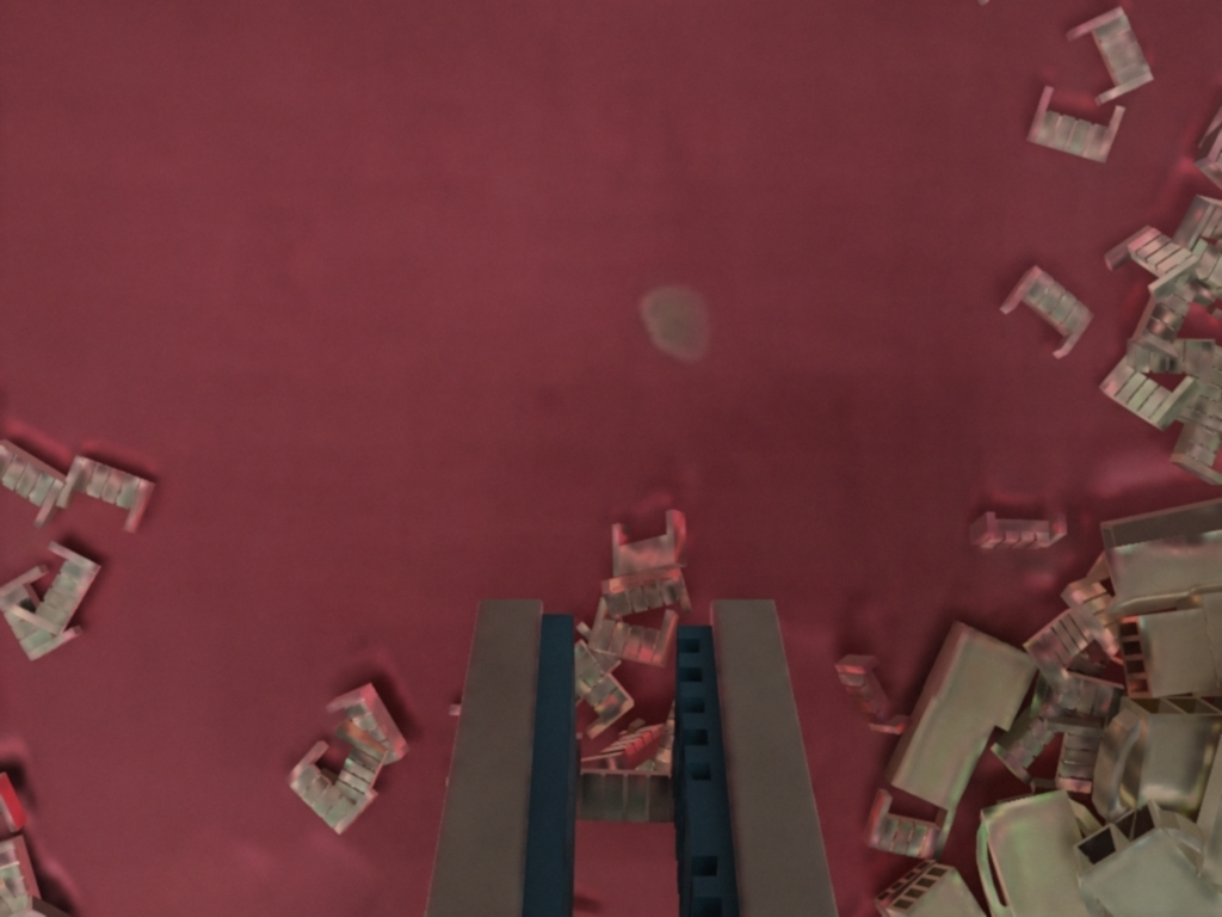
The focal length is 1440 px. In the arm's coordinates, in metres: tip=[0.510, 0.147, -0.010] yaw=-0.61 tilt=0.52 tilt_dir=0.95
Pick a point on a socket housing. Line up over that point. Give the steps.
Socket housing: pixel (989, 688)
Where the gripper would land: (618, 604)
Error right in the picture ≈ 0.053 m
Error up in the picture ≈ -0.012 m
Picture right, in the arm's axes = (cos(yaw), sin(yaw)) = (cos(-0.61), sin(-0.61)) = (0.820, -0.573)
Picture up, in the arm's axes = (-sin(yaw), cos(yaw)) = (0.573, 0.820)
Move = error right × picture right + error up × picture up = 0.053 × (0.820, -0.573) + (-0.012) × (0.573, 0.820) = (0.037, -0.040) m
Target = tip + move = (0.510, 0.147) + (0.037, -0.040) = (0.547, 0.107) m
Distance to move = √(0.037² + (-0.040)²) = 0.054 m
Lined up already (within 0.02 m)? 0.054 ≥ 0.02, so no
